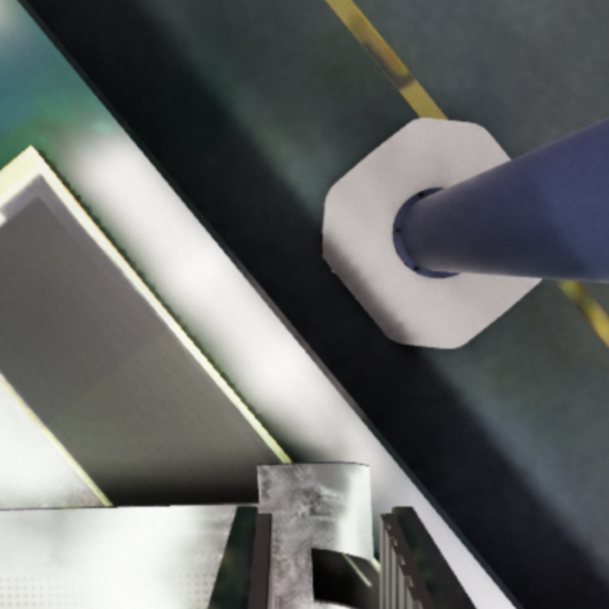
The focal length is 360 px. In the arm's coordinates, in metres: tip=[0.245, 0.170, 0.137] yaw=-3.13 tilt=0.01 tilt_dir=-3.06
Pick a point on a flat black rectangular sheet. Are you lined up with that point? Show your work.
Flat black rectangular sheet: pixel (114, 426)
Spot straight below the gripper: (304, 420)
Error right in the picture ≈ -0.073 m
Error up in the picture ≈ 0.000 m
Picture right, in the arm's axes = (cos(yaw), sin(yaw)) = (cos(-3.13), sin(-3.13)) = (-1.000, -0.012)
Picture up, in the arm's axes = (-sin(yaw), cos(yaw)) = (0.012, -1.000)
Move = error right × picture right + error up × picture up = -0.073 × (-1.000, -0.012) + 0.000 × (0.012, -1.000) = (0.073, 0.001) m
Target = tip + move = (0.245, 0.170) + (0.073, 0.001) = (0.318, 0.171) m
Length of the move = √(0.073² + 0.001²) = 0.073 m
Lined up (within 0.02 m)? 0.073 ≥ 0.02, so no
